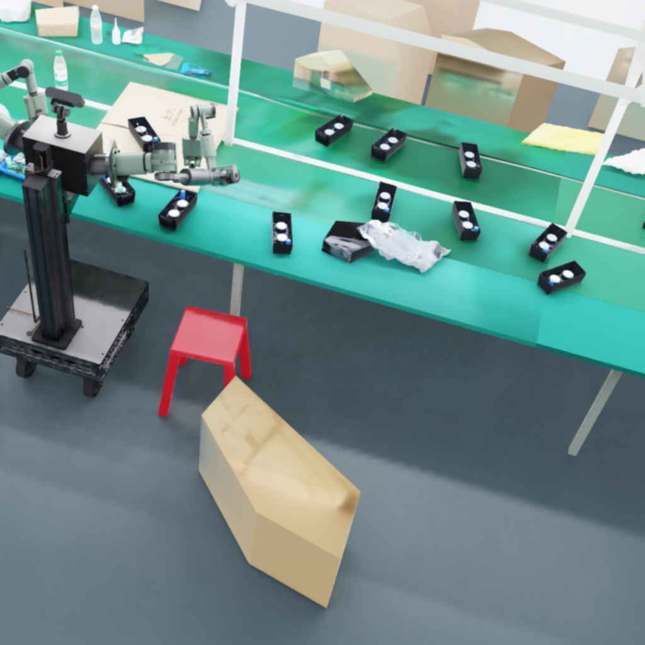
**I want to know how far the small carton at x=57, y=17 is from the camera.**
about 536 cm

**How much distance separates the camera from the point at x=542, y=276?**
about 438 cm

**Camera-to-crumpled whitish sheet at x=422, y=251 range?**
about 440 cm

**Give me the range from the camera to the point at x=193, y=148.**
about 429 cm

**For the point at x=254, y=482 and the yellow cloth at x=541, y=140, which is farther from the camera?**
the yellow cloth at x=541, y=140

